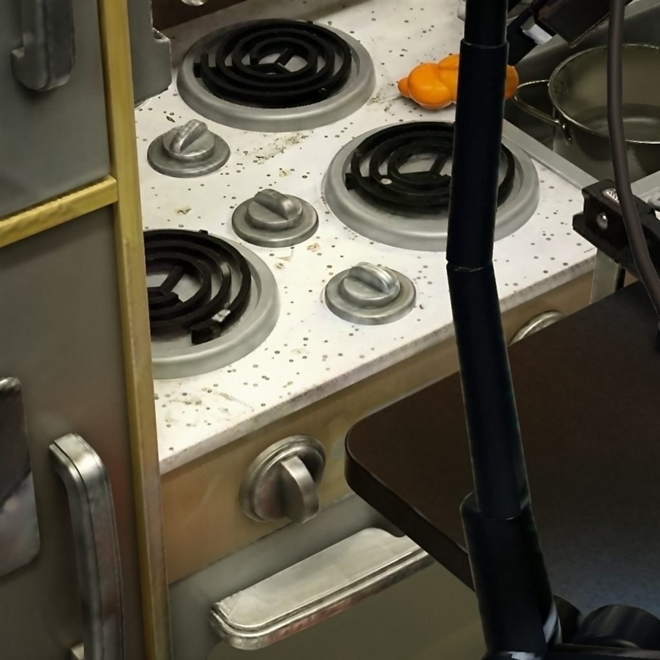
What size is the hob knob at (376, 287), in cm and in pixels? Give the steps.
Physical span: about 3.4 cm
Endpoints: (344, 278), (398, 293)
Apparent span = sqrt((398 - 344)^2 + (293 - 278)^2) = 56 px
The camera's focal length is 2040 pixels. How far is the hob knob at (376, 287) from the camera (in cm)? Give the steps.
Distance = focal length * physical span / apparent span = 2040 * 3.4 / 56 = 123.9 cm
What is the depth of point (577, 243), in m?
1.240
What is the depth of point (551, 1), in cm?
127.3
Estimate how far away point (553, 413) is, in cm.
89.8
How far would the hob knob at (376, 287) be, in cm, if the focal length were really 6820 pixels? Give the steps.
Distance = focal length * physical span / apparent span = 6820 * 3.4 / 56 = 414.1 cm
